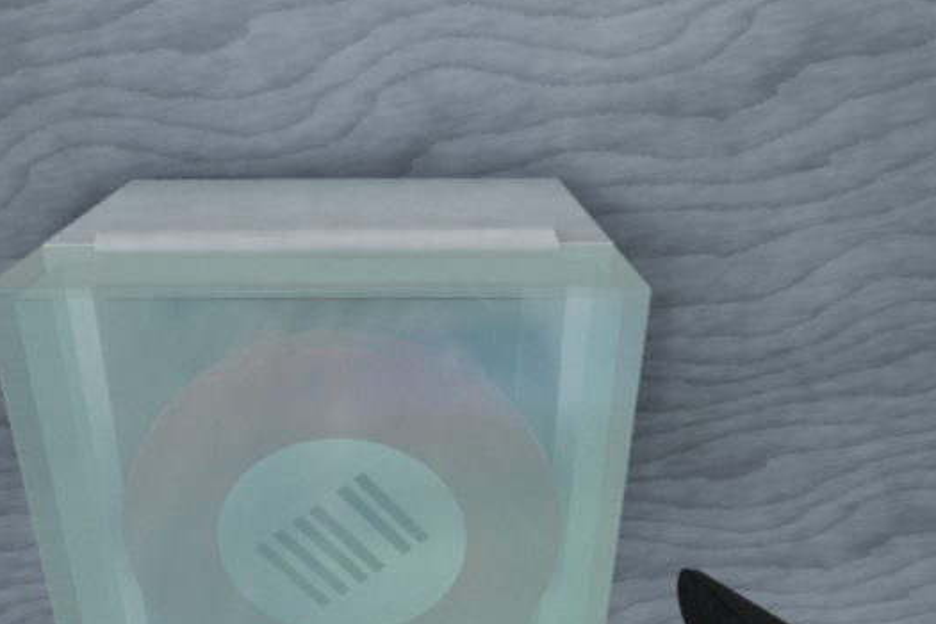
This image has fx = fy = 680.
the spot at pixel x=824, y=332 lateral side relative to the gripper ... Right
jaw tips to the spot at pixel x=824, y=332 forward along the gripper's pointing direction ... 1.1 inches
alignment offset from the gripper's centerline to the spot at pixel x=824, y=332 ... 3.6 inches to the right, then 1.1 inches up
